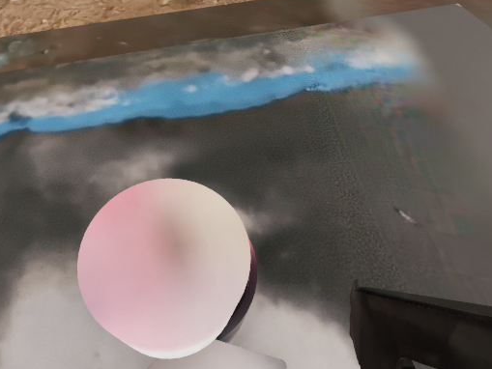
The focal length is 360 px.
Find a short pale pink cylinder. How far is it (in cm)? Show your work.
Location: (185, 250)
Opposite edges: (121, 340), (206, 187)
Apparent span = sqrt((206 - 121)^2 + (340 - 187)^2) = 175 px
Actual span ≈ 5.3 cm
Depth = focal length * actual span / apparent span = 360 * 5.3 / 175 = 10.9 cm
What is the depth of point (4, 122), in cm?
22.7
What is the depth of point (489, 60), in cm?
26.6
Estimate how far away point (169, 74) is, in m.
0.256
